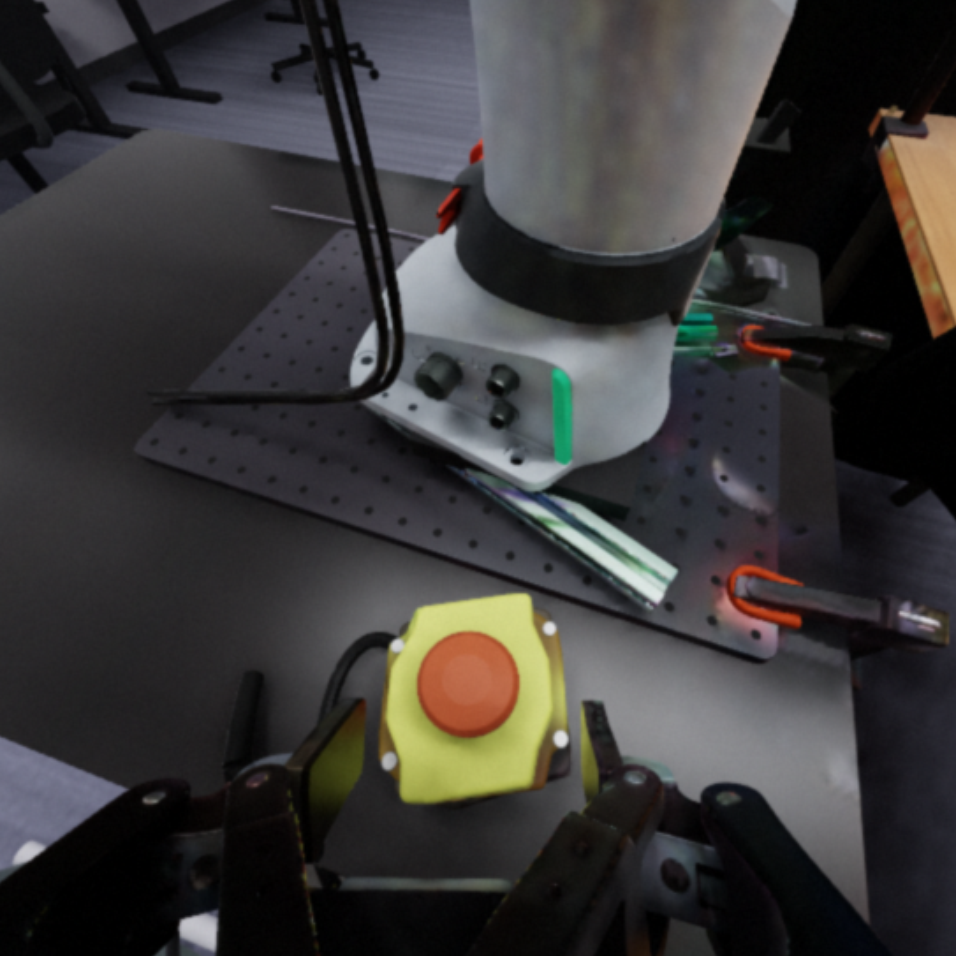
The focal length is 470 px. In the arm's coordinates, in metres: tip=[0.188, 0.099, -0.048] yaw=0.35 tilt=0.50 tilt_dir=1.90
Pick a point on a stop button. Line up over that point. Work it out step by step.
Stop button: at (451, 742)
Going straight down, the gripper lands at: (478, 730)
Offset right in the image ≈ -0.013 m
Offset up in the image ≈ -0.004 m
Image right, in the arm's axes = (cos(yaw), sin(yaw)) = (cos(0.35), sin(0.35)) = (0.939, 0.343)
Image up, in the arm's axes = (-sin(yaw), cos(yaw)) = (-0.343, 0.939)
Move = offset right × image right + offset up × image up = -0.013 × (0.939, 0.343) + (-0.004) × (-0.343, 0.939) = (-0.011, -0.008) m
New position = tip + move = (0.188, 0.099) + (-0.011, -0.008) = (0.177, 0.091) m
Distance to move = √((-0.011)² + (-0.008)²) = 0.014 m
Lined up before the move (within 0.02 m)? 0.014 < 0.02, so yes
